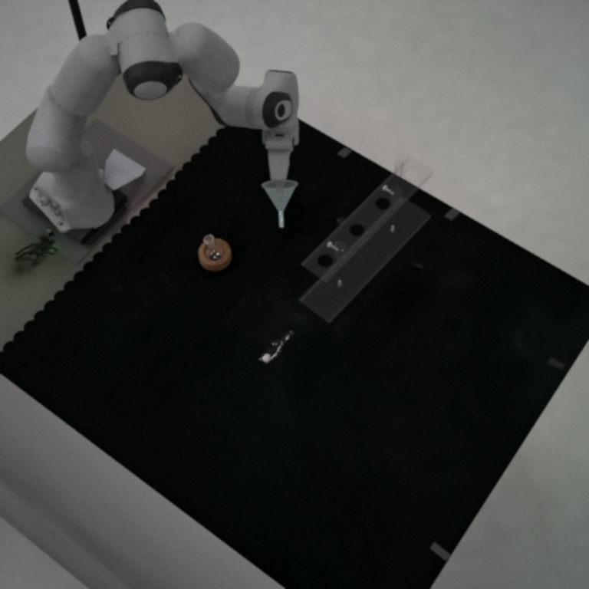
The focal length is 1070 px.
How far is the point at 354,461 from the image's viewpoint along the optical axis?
2.381 meters

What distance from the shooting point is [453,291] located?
2599 mm

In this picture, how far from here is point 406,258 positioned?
104.37 inches

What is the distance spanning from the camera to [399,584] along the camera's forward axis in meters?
2.241

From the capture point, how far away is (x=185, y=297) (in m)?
2.604

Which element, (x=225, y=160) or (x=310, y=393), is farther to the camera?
(x=225, y=160)

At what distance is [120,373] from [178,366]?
13.7 cm

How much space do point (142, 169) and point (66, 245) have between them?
28.8 centimetres

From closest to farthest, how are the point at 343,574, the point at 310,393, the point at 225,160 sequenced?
the point at 343,574
the point at 310,393
the point at 225,160

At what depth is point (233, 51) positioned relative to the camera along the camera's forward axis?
228.1 centimetres

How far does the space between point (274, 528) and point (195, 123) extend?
1.148 m

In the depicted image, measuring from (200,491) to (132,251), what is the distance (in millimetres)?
662

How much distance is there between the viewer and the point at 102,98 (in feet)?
7.459

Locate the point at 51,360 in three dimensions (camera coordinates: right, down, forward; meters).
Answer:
(-0.574, 0.155, 2.525)

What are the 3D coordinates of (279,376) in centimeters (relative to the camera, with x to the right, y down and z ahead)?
(-3.5, 19.1, 249.2)

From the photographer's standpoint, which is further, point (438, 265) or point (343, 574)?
point (438, 265)

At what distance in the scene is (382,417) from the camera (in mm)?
2434
